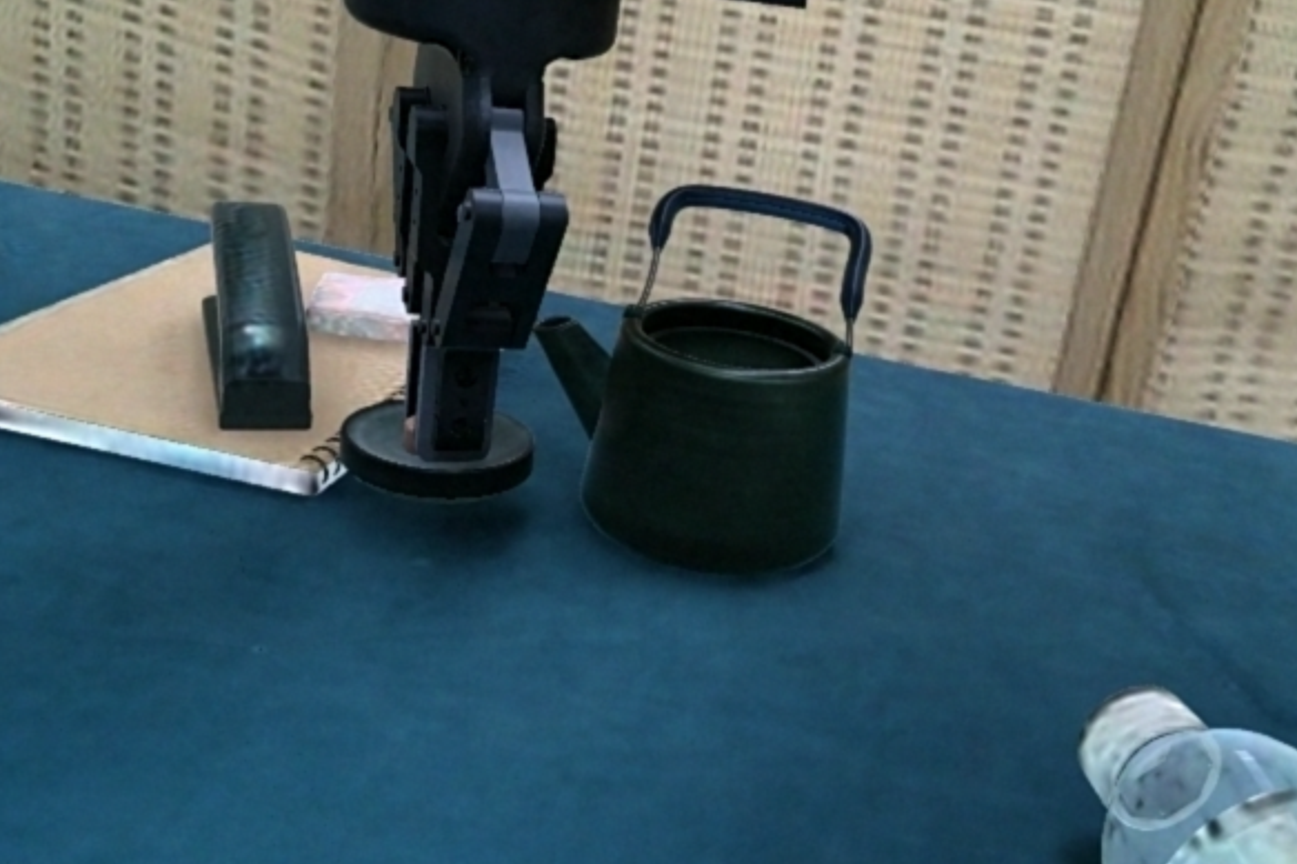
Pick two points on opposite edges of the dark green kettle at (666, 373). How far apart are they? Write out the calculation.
True size ≈ 9.9 cm
Edge pixels: (549, 360), (848, 395)
Size in the image = sqrt((848 - 549)^2 + (395 - 360)^2) = 301 px
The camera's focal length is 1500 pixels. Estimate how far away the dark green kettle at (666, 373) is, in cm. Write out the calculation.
Depth = focal length * true size / size in the image = 1500 * 9.9 / 301 = 49.3 cm
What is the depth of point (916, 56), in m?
0.881
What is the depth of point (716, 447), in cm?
46.4
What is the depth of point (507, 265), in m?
0.402
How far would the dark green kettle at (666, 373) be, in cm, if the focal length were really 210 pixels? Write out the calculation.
Depth = focal length * true size / size in the image = 210 * 9.9 / 301 = 6.9 cm
